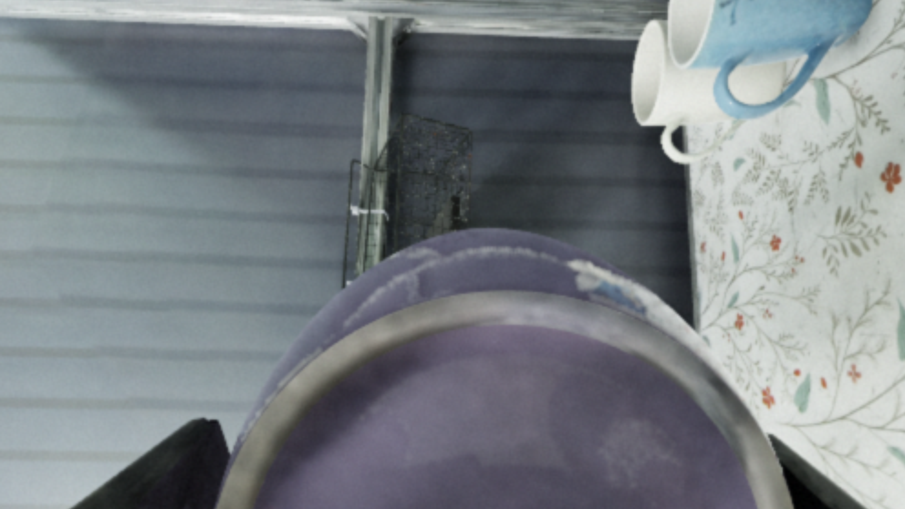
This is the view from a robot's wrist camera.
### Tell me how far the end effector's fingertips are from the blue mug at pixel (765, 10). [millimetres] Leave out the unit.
345

